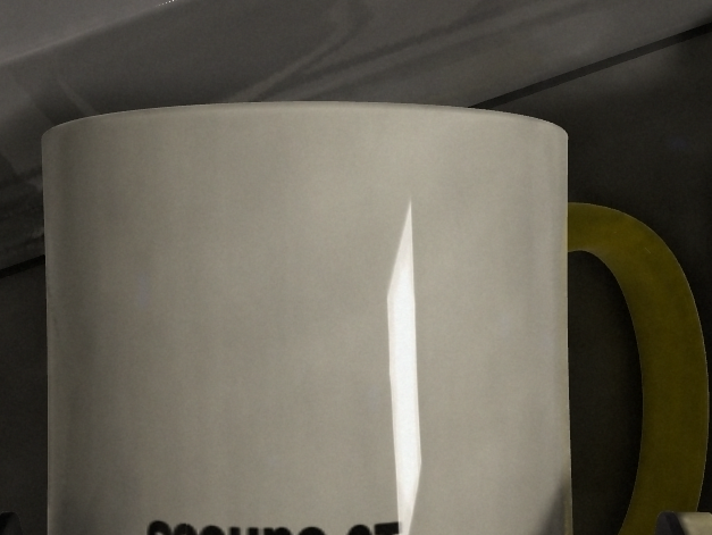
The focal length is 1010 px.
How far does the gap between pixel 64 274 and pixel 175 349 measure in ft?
0.077

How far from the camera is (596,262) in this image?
0.659 feet

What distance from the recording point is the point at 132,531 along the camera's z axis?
127 mm

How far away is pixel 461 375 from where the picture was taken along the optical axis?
12.7cm

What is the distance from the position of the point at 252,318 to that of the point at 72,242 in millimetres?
30

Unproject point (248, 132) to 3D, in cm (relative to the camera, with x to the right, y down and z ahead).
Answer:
(-1.3, -1.6, 12.1)

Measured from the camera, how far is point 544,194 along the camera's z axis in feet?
0.454

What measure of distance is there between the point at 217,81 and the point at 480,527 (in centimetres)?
8.3

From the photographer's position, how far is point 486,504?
12.9 cm

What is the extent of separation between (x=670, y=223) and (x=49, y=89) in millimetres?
121

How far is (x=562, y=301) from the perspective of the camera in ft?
0.480

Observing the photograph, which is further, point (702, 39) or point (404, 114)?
point (702, 39)

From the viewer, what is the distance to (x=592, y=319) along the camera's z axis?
20.1 centimetres

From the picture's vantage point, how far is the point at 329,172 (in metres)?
0.121

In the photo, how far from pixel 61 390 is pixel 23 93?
0.042 m

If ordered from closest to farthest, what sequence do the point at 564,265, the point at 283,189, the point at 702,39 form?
the point at 283,189, the point at 564,265, the point at 702,39

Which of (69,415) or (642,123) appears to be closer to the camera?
(69,415)

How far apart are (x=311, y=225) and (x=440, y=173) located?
0.057 ft

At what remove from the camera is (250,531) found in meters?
0.122

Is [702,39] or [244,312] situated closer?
[244,312]

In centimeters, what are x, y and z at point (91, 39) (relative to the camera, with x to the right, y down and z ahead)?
(-3.5, -3.0, 13.5)

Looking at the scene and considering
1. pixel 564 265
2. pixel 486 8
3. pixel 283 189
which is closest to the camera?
pixel 283 189

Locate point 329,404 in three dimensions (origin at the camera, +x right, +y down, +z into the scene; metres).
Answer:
(-0.003, 0.017, 0.122)
